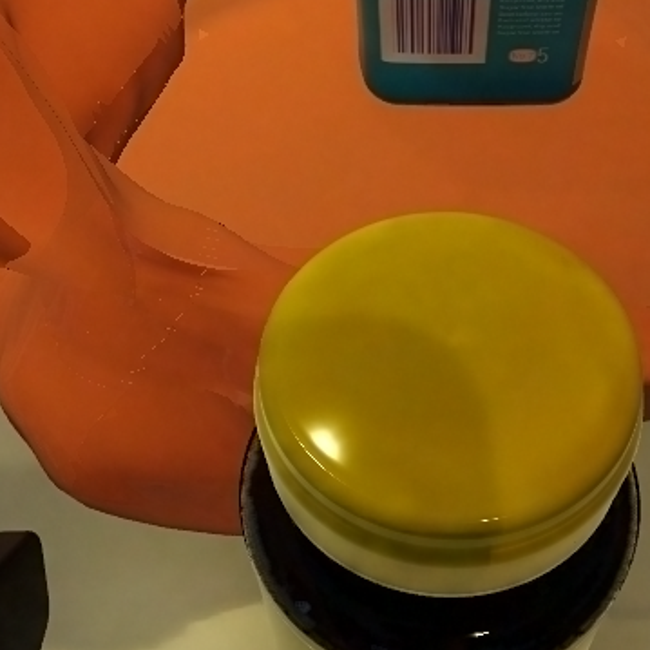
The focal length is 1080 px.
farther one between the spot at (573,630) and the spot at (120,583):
The spot at (120,583)
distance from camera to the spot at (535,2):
245 mm
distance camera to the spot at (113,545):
217 mm
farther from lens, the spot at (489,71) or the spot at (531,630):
The spot at (489,71)
